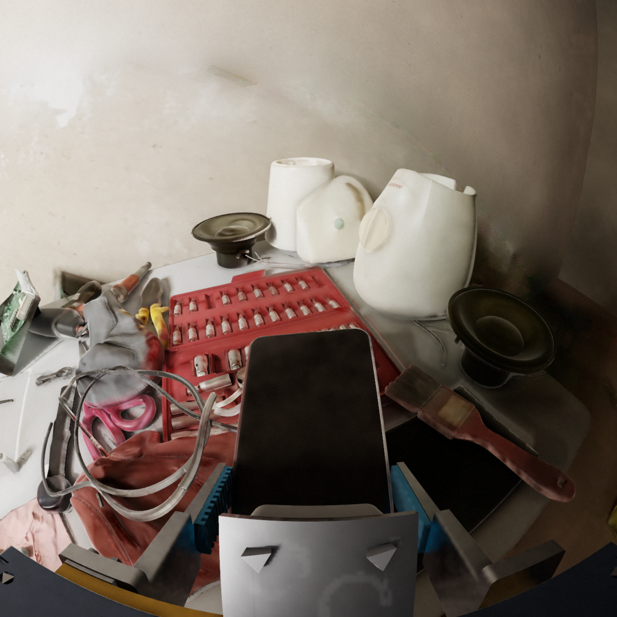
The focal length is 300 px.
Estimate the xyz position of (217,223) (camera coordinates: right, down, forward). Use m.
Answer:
(-0.166, -0.155, 0.520)

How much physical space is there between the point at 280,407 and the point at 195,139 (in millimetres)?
522

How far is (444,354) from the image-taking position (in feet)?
1.092

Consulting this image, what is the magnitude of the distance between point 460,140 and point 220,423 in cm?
101.7

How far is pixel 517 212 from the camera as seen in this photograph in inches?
45.83

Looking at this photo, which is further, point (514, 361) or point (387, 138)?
point (387, 138)

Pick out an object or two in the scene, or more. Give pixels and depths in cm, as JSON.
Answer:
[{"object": "black speaker", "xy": [518, 329], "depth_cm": 29.1}, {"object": "pink scissors", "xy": [118, 436], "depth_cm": 22.8}, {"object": "red handled paint brush", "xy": [428, 391], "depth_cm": 25.0}, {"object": "white appliance", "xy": [435, 248], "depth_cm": 31.6}]

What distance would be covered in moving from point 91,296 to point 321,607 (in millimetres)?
534

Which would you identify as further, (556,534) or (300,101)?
(556,534)

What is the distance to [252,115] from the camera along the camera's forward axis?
0.501 metres

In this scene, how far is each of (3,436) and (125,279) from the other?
0.312m

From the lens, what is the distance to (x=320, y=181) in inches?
18.09

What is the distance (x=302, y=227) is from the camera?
0.463 metres

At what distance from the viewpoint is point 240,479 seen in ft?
0.417

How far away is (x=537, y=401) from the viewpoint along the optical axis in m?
0.267

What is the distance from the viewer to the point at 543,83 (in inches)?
32.43

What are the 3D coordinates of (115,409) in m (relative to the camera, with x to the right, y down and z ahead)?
(-0.196, 0.103, 0.252)

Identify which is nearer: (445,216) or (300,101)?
(445,216)
